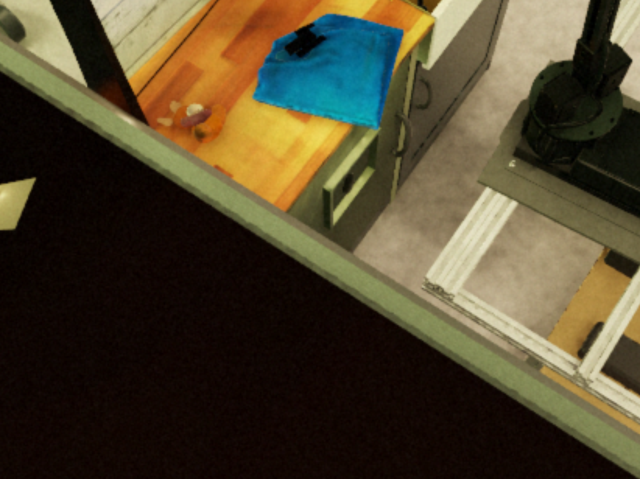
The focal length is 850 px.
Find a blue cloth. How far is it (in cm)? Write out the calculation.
Position in the image: (354, 83)
Endpoints: (271, 50), (390, 80)
Size in the image = sqrt((390 - 271)^2 + (80 - 50)^2) = 123 px
Real size ≈ 15.5 cm
Distance = focal length * real size / size in the image = 850 * 15.5 / 123 = 107.1 cm
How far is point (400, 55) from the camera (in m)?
1.070
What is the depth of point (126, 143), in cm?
90.3
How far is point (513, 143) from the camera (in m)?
1.005
